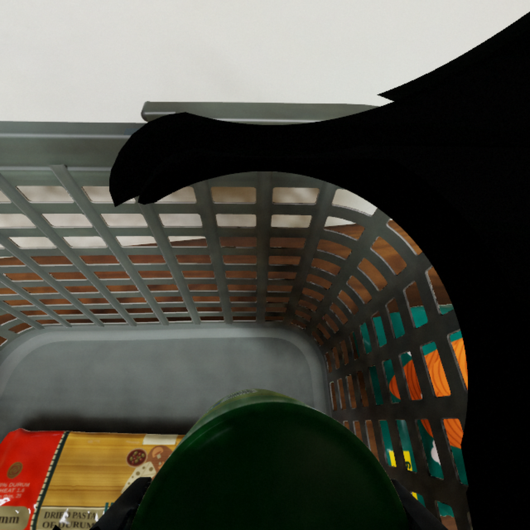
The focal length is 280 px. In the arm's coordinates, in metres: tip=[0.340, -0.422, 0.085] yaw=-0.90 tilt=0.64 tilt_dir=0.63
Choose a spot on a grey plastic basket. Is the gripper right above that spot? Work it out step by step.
Grey plastic basket: at (158, 373)
Going straight down, the gripper lands at: (262, 474)
Error right in the picture ≈ -0.112 m
Error up in the picture ≈ 0.070 m
Picture right, in the arm's axes = (cos(yaw), sin(yaw)) = (cos(-0.90), sin(-0.90)) = (0.622, -0.783)
Picture up, in the arm's axes = (-sin(yaw), cos(yaw)) = (0.783, 0.622)
Move = error right × picture right + error up × picture up = -0.112 × (0.622, -0.783) + 0.070 × (0.783, 0.622) = (-0.015, 0.131) m
New position = tip + move = (0.340, -0.422) + (-0.015, 0.131) = (0.325, -0.291) m
Length of the move = √((-0.015)² + 0.131²) = 0.132 m
Lined up (within 0.02 m)? 0.132 ≥ 0.02, so no
